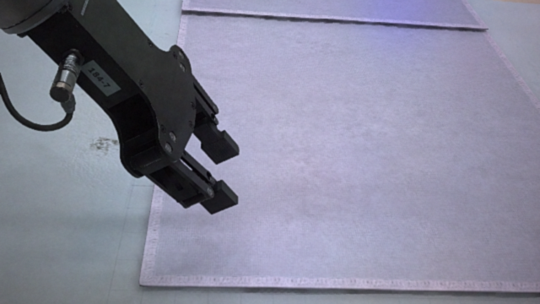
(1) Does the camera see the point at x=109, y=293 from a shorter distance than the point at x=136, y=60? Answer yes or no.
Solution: no
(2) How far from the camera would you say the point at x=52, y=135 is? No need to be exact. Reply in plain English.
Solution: About 46 centimetres.
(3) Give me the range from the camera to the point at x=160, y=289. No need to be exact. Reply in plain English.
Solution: I'd estimate 35 centimetres.
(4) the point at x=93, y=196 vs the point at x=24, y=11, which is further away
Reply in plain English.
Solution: Probably the point at x=93, y=196.
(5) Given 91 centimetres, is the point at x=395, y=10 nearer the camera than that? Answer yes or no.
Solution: yes
